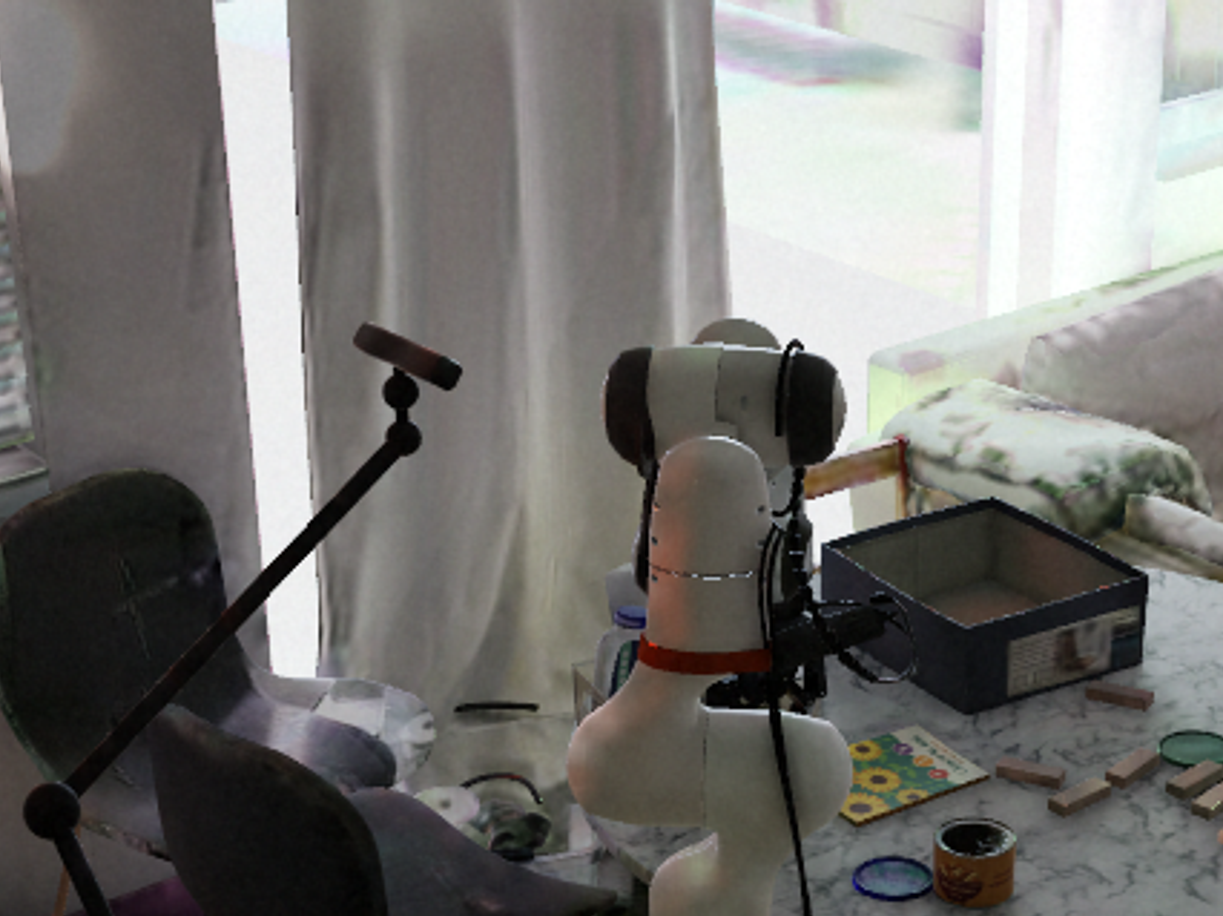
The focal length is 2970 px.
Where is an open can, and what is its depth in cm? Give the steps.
Pixel: (974, 877)
Endpoints: (933, 864), (1015, 864)
Apparent size = 1015 - 933 = 82 px
Real size ≈ 8.5 cm
Distance = focal length * real size / apparent size = 2970 * 8.5 / 82 = 307.9 cm
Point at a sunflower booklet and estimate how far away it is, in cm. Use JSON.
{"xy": [925, 768], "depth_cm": 339.1}
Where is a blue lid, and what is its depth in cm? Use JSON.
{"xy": [871, 880], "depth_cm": 318.6}
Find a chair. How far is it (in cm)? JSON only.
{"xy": [322, 894], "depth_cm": 348.8}
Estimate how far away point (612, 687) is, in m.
3.396
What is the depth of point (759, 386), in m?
2.623
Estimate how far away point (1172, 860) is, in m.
3.194
